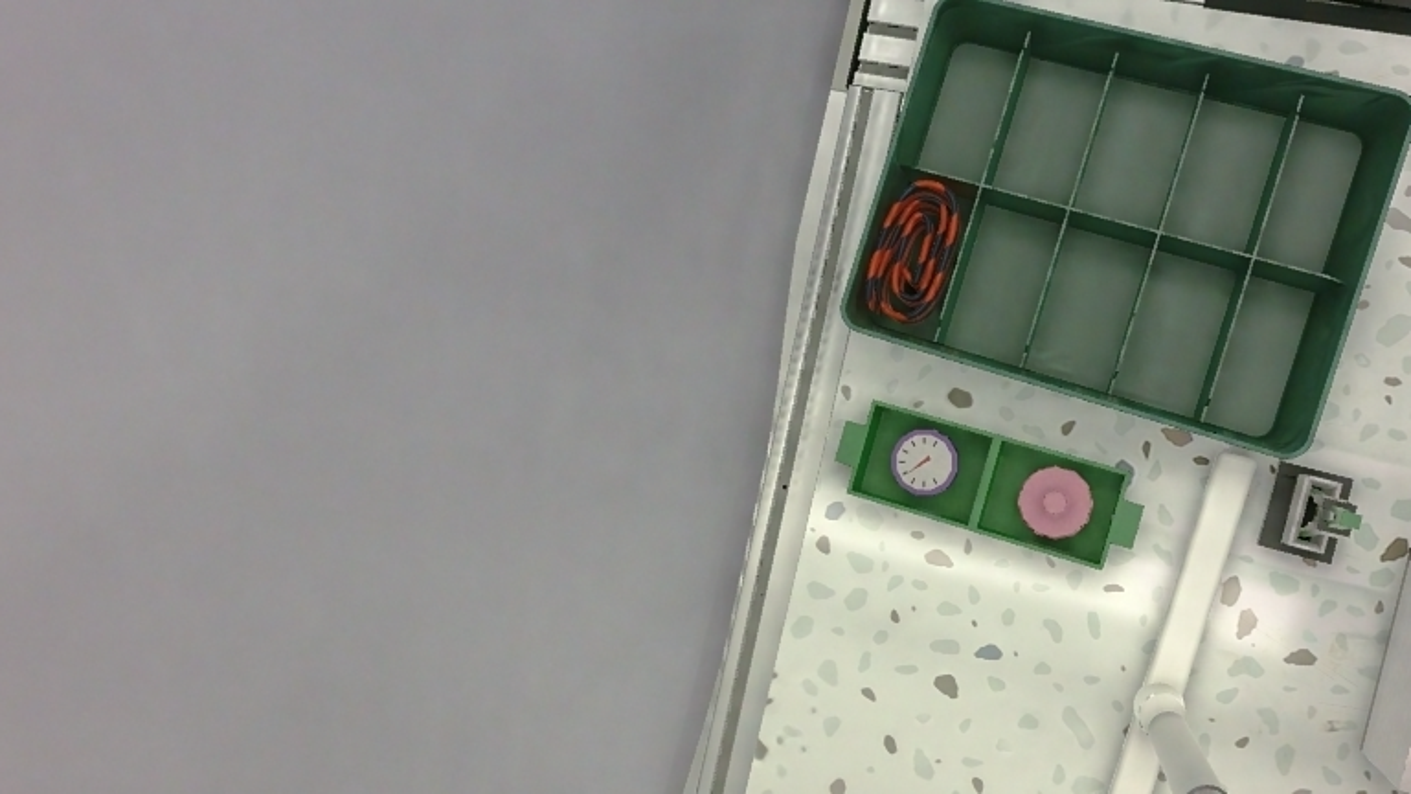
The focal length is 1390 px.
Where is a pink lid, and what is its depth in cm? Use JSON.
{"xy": [1053, 508], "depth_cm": 92.6}
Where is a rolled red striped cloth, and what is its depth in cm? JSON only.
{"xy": [925, 203], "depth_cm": 94.5}
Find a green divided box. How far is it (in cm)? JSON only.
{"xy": [1055, 136], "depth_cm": 97.9}
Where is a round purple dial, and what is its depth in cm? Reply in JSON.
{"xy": [926, 460], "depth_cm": 97.1}
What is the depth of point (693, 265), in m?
0.816
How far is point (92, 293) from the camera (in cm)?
34.9
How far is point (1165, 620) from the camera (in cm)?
93.1
